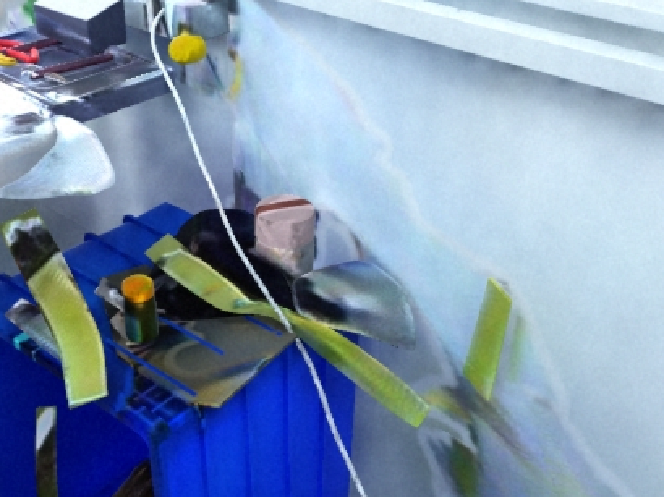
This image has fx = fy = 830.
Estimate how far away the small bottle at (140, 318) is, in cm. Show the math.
True size ≈ 8.7 cm
Edges: (137, 275), (142, 343)
Size in the image = √((142 - 137)² + (343 - 275)²) = 68 px
Depth = focal length · true size / size in the image = 830 · 8.7 / 68 = 106.2 cm
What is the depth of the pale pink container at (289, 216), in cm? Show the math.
True size ≈ 11.4 cm
Edges: (285, 194), (285, 276)
Size in the image = 276 - 194 = 82 px
Depth = focal length · true size / size in the image = 830 · 11.4 / 82 = 115.4 cm
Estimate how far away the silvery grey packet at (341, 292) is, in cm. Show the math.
True size ≈ 17.1 cm
Edges: (294, 279), (412, 313)
Size in the image = √((412 - 294)² + (313 - 279)²) = 123 px
Depth = focal length · true size / size in the image = 830 · 17.1 / 123 = 115.4 cm
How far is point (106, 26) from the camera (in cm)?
116.5
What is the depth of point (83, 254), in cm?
121.6
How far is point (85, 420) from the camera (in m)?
1.394
